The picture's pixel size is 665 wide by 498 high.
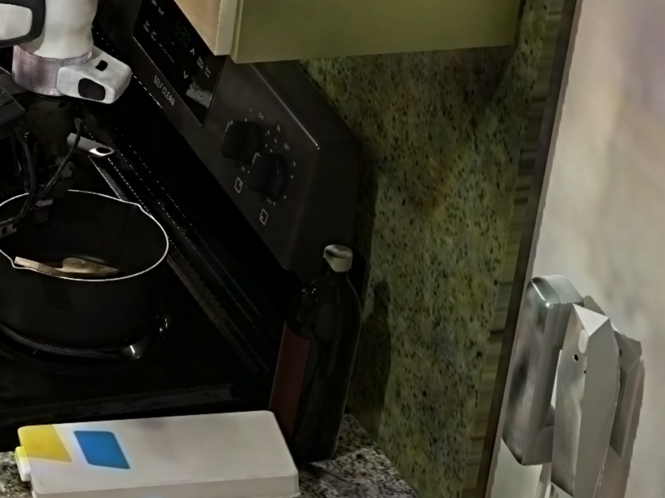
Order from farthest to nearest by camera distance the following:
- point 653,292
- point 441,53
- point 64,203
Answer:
point 64,203
point 441,53
point 653,292

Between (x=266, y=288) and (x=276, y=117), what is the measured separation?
240 millimetres

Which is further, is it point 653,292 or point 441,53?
point 441,53

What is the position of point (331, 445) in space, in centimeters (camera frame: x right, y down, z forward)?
(-0.1, 21.7, 414.9)

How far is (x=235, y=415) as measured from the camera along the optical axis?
4.09 meters

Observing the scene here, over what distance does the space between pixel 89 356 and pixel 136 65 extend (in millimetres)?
454

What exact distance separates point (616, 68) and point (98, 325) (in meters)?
0.75

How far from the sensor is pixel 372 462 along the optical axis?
13.679 ft

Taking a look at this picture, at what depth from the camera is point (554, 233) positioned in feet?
12.64

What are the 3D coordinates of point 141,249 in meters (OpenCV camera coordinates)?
(-0.218, 0.000, 4.290)

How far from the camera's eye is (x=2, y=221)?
4254 mm

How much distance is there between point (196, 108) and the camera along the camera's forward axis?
4.32m

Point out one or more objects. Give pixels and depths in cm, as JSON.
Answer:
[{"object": "stove knob", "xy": [261, 171], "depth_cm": 412.5}, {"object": "dark bottle", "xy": [326, 349], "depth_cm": 407.3}]

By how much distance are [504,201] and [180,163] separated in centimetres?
71.7

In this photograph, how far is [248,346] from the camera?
423.1 centimetres

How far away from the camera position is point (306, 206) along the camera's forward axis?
4.09 m

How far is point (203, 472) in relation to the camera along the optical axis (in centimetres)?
397.8

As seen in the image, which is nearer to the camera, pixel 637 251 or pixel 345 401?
pixel 637 251
